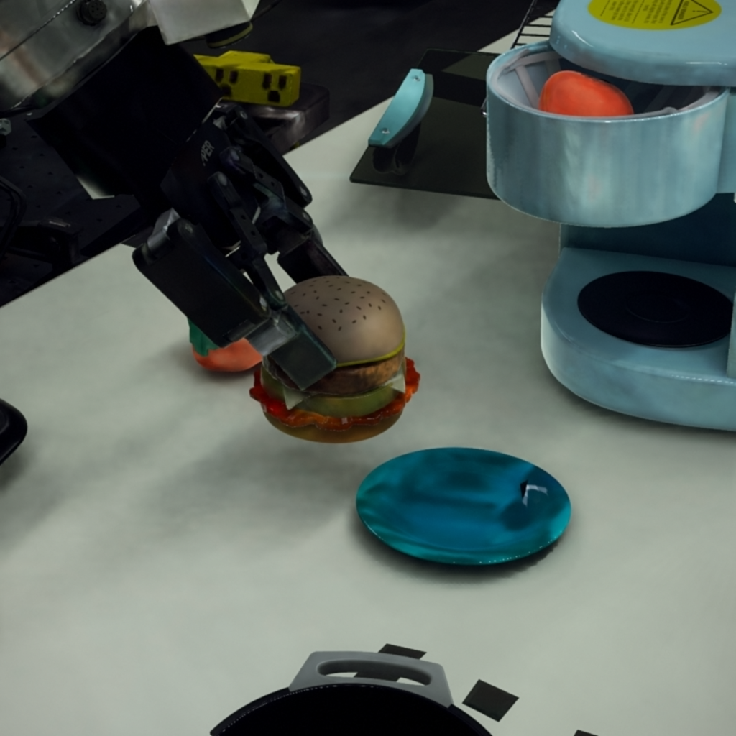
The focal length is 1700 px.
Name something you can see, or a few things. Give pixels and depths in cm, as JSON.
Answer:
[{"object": "teal plate", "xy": [458, 500], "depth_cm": 83.8}]

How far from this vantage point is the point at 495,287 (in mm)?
1037

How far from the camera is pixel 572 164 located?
77.5 cm

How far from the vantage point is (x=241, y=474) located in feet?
2.845

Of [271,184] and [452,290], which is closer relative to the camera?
[271,184]

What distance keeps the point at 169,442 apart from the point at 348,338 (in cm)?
16.4

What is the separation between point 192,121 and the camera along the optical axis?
2.399 feet

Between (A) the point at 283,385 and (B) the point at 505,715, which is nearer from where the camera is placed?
(B) the point at 505,715

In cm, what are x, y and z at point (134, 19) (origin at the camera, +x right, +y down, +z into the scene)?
(-9.7, -14.6, 70.9)

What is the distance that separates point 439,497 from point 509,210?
34.1 centimetres

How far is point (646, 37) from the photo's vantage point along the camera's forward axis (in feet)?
2.662

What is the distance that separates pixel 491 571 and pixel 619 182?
18.9cm

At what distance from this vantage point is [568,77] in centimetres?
80.8

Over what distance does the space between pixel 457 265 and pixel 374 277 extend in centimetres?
5.4

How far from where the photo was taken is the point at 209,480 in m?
0.862

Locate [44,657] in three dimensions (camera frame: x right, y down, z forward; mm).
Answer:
(-142, 127, 746)

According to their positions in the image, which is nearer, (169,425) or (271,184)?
(271,184)

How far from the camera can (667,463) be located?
2.853ft
